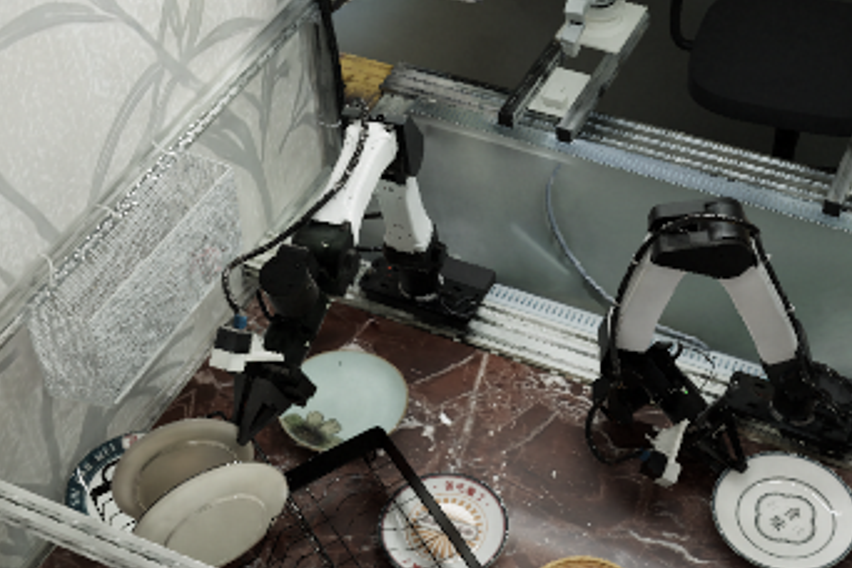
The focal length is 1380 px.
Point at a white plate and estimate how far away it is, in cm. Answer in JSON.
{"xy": [768, 529], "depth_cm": 189.9}
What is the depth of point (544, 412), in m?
2.072
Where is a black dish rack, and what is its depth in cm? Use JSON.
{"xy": [335, 454], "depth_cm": 194.1}
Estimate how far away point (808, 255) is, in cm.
230.9
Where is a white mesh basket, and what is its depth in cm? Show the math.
Position in the image: (222, 225)
Edge pixels: (44, 385), (221, 164)
Size in the image = sqrt((221 - 44)^2 + (385 - 164)^2) = 283 px
Actual size ≈ 38.9 cm
Distance from the camera = focal length * actual size / size in the image = 1380 * 38.9 / 283 = 189.7 cm
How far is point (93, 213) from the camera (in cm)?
188.1
